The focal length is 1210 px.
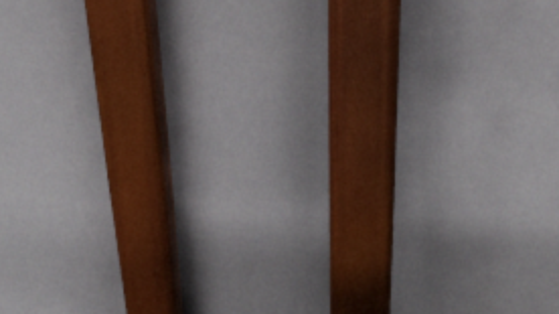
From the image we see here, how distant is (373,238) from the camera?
131 millimetres

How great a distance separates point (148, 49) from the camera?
13.5 centimetres

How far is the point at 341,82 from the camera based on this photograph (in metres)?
0.122

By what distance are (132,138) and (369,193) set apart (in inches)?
1.19

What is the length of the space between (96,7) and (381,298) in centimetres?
4.5

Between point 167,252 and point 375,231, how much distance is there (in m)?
0.032

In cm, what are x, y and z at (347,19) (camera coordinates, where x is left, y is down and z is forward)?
(-0.7, -1.3, 11.8)

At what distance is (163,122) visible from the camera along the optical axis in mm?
143

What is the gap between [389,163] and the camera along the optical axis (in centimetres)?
12.6

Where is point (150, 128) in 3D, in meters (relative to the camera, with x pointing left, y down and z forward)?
(0.015, -0.003, 0.141)

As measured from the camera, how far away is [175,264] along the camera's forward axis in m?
0.154

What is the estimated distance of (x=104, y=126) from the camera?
14.1cm

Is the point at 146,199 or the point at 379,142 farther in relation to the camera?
the point at 146,199

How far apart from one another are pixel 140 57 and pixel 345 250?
31mm

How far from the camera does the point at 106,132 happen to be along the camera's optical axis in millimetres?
141
